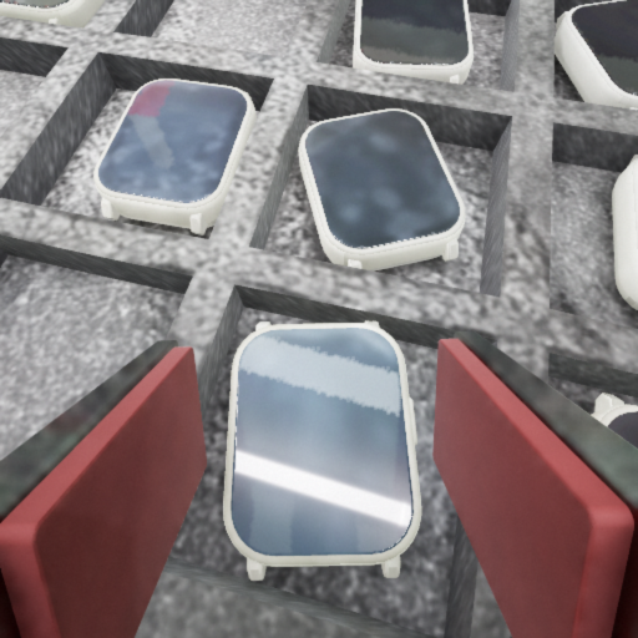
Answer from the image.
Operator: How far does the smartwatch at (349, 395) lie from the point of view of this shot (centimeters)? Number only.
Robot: 8.6
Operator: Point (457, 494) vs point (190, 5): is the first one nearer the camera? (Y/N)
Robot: Y
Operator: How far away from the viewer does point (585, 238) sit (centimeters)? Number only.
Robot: 11.6
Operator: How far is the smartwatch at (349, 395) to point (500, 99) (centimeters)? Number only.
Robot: 9.8
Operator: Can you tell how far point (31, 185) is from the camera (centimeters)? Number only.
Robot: 11.9
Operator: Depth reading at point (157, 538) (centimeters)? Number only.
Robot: 5.3
